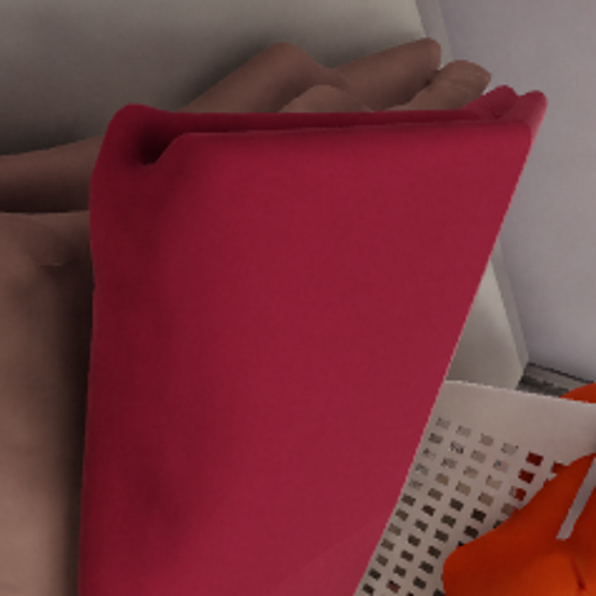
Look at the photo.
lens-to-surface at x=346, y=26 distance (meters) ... 0.254
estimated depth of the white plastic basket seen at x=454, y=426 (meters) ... 0.434
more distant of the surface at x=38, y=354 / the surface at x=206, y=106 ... surface at x=206, y=106
